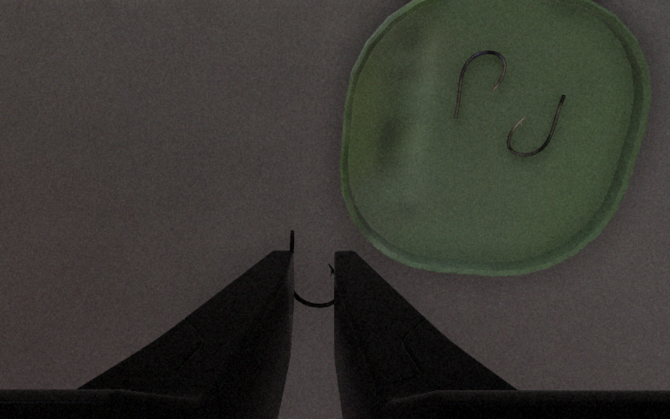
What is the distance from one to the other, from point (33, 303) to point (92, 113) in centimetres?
5.9

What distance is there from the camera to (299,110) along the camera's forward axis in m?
0.131

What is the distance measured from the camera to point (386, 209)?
0.451 ft

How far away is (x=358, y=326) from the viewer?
0.077 meters

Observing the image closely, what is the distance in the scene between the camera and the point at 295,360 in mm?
161

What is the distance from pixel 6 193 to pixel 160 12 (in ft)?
0.201

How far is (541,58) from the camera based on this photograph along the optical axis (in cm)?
12.2

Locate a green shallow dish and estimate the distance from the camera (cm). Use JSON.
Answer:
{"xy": [499, 224], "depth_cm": 13.9}

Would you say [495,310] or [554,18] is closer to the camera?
[554,18]

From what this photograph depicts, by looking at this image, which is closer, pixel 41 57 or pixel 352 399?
pixel 352 399

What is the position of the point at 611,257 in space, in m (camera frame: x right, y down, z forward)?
(0.071, 0.012, 0.145)

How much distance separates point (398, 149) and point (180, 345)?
7.5cm

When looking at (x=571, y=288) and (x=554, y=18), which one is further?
(x=571, y=288)

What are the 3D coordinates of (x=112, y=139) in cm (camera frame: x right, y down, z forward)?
(-5.3, -1.7, 13.4)

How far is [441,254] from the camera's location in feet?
0.467

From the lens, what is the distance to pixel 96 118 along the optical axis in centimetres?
13.2

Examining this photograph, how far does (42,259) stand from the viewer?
149mm

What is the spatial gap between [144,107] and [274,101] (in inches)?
1.19
